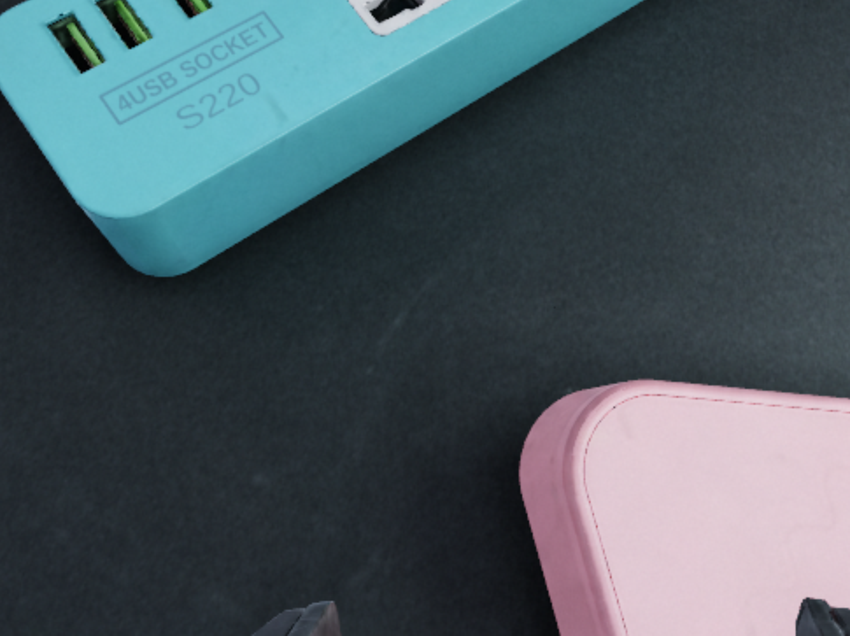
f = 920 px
The gripper's remaining advance to be level with the surface at (582, 452) is 4.5 centimeters.
Along the tool axis, the surface at (624, 430) sits beyond the tool tip by 4.9 centimeters.
The side offset from the fingertips to the surface at (402, 596) works out to 3.1 centimeters to the left.
Taken left-right from the claw, the surface at (624, 430) is located 0.9 centimeters to the right.
